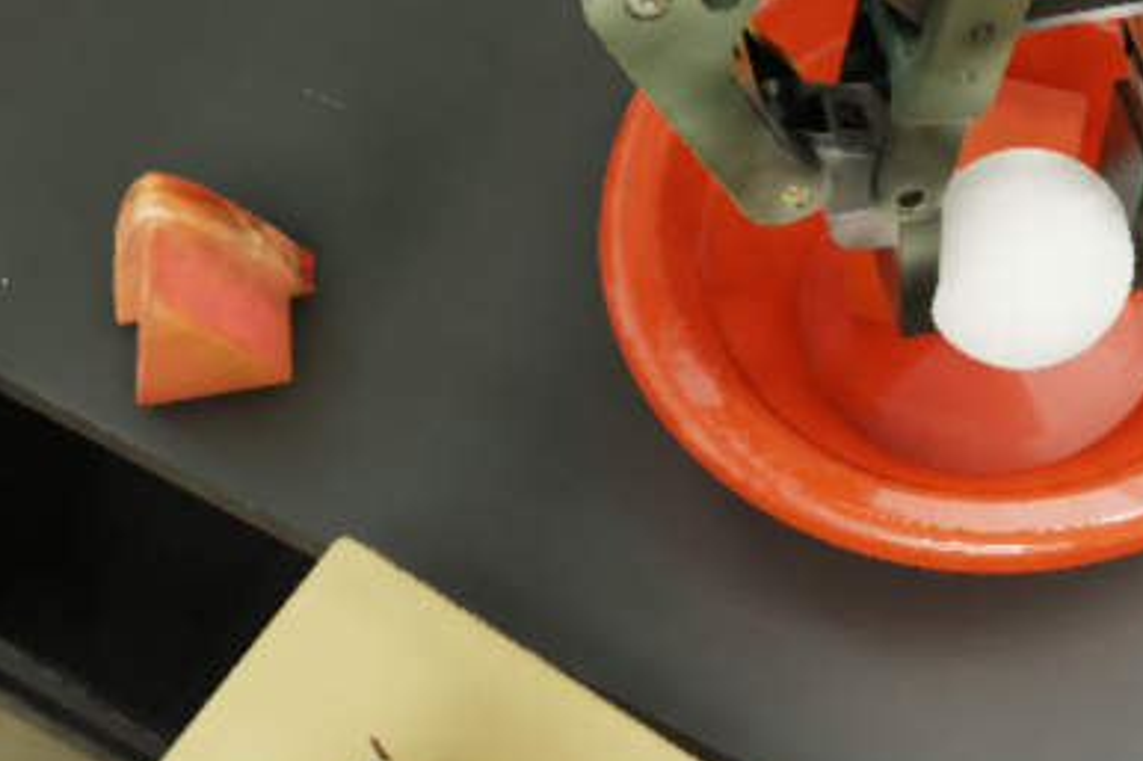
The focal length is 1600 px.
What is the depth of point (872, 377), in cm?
39.5
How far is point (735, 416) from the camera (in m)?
0.336
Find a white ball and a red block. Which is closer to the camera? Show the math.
White ball: pixel (1005, 256), depth ≈ 27.2 cm
Red block: pixel (205, 267), depth ≈ 39.1 cm
Depths: 27.2 < 39.1
Closer: white ball
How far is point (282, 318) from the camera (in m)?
0.412
